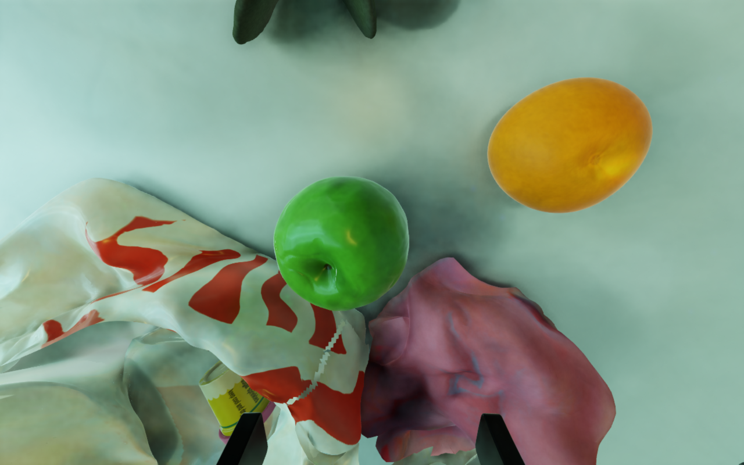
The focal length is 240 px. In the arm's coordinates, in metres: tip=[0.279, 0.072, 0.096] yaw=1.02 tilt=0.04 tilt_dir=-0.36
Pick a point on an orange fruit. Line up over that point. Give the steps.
Orange fruit: at (544, 168)
Where the gripper would land: (371, 273)
Gap right in the picture ~ 0.087 m
Gap up in the picture ~ 0.096 m
Picture right, in the arm's axes = (cos(yaw), sin(yaw)) = (cos(1.02), sin(1.02)) = (0.523, 0.852)
Picture up, in the arm's axes = (-sin(yaw), cos(yaw)) = (-0.852, 0.523)
Move = gap right * picture right + gap up * picture up = 0.087 * (0.523, 0.852) + 0.096 * (-0.852, 0.523) = (-0.036, 0.124) m
Goal = tip + move = (0.279, 0.072) + (-0.036, 0.124) = (0.243, 0.196) m
Length of the move = sqrt((-0.036)**2 + 0.124**2) = 0.129 m
Already lined up (within 0.02 m)? 0.129 >= 0.02, so no
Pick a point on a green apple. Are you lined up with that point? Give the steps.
Green apple: at (337, 259)
Where the gripper would land: (371, 273)
Gap right in the picture ~ -0.015 m
Gap up in the picture ~ 0.057 m
Picture right, in the arm's axes = (cos(yaw), sin(yaw)) = (cos(1.02), sin(1.02)) = (0.523, 0.852)
Picture up, in the arm's axes = (-sin(yaw), cos(yaw)) = (-0.852, 0.523)
Move = gap right * picture right + gap up * picture up = -0.015 * (0.523, 0.852) + 0.057 * (-0.852, 0.523) = (-0.056, 0.017) m
Goal = tip + move = (0.279, 0.072) + (-0.056, 0.017) = (0.223, 0.089) m
Length of the move = sqrt((-0.056)**2 + 0.017**2) = 0.059 m
Lined up (within 0.02 m)? 0.059 >= 0.02, so no
